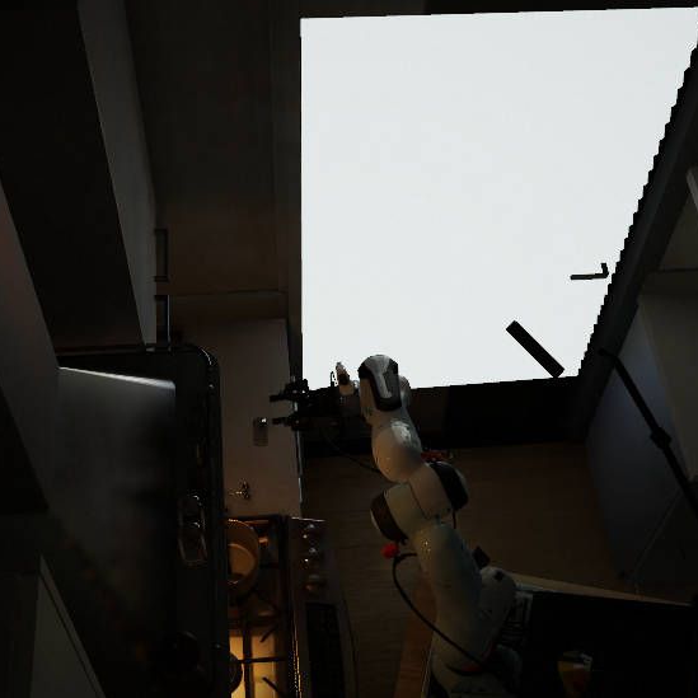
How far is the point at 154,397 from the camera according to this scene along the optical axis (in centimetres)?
207.4

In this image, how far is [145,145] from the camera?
8.735 feet

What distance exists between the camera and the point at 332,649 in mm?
2697

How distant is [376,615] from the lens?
3.689 meters

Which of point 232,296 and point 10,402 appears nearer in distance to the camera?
point 10,402

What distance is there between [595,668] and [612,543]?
1236 millimetres

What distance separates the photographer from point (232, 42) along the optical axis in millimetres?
2480

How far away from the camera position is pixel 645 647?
2677 mm

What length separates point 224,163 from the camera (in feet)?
9.123

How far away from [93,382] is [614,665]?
4.893 feet

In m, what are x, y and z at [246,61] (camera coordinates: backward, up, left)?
(-2.527, 0.651, 0.233)

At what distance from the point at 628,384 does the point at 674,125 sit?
2.293 ft

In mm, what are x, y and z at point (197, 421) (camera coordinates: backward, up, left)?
(-2027, -132, 276)

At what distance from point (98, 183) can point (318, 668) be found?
1.336 metres

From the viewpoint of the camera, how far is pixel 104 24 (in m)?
1.959

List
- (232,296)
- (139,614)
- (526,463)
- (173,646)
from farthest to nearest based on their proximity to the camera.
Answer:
(526,463) → (232,296) → (139,614) → (173,646)

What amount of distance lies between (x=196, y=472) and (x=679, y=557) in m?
2.079

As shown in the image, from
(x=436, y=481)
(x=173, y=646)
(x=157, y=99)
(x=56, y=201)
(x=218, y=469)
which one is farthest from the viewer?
(x=157, y=99)

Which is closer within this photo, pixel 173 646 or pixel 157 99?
pixel 173 646

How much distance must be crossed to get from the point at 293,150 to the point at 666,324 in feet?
4.202

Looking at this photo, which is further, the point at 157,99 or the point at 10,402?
the point at 157,99

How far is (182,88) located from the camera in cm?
257.4

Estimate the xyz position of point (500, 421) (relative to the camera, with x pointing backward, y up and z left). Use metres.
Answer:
(-4.092, -0.268, -0.559)
